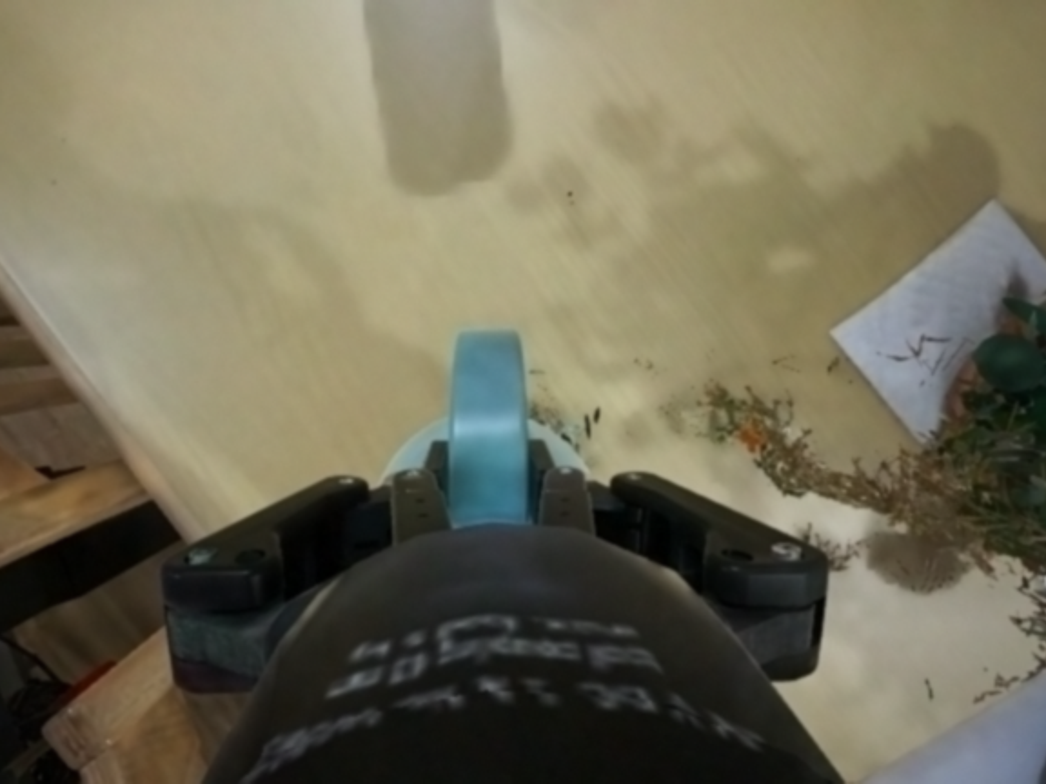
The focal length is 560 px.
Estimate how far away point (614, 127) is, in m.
0.399
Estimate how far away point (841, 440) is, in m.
0.407
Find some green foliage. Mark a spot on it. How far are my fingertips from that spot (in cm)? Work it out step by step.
Where the fingertips would meet: at (487, 467), depth: about 20.8 cm
Green foliage: at (1005, 351), depth: about 22.2 cm
Forward = object depth - fingertip depth = 22.2 - 20.8 = 1.4 cm
Right of the fingertips: about 20.5 cm
Down from the fingertips: about -4.4 cm
Total distance = sqrt(forward^2 + right^2 + down^2) = sqrt(1.4^2 + 20.5^2 + (-4.4)^2) = 21.0 cm
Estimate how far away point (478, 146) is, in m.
0.403
